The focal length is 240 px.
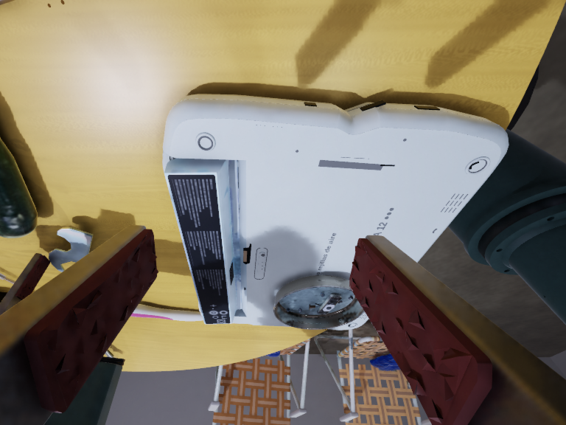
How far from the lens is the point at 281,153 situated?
142mm

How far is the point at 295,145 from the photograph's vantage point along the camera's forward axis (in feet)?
0.459

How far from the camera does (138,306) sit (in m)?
0.288

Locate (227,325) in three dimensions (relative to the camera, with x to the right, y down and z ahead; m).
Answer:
(-0.090, 0.175, 0.355)

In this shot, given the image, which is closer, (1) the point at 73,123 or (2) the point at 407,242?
(1) the point at 73,123

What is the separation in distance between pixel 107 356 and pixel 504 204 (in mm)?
659

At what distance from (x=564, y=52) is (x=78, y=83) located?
1297 millimetres

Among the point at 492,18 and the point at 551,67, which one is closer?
the point at 492,18

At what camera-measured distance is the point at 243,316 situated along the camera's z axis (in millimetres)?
278

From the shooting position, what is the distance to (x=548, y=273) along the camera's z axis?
0.325 meters

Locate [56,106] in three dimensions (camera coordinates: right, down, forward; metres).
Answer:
(-0.147, -0.068, 0.131)

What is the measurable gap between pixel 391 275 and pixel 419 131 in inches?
4.52

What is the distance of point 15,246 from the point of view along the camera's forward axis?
8.20 inches

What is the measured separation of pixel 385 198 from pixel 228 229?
112 mm

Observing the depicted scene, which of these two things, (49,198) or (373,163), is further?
(49,198)

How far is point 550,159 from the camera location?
1.245 feet

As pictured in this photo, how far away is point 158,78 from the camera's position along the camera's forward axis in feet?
0.429
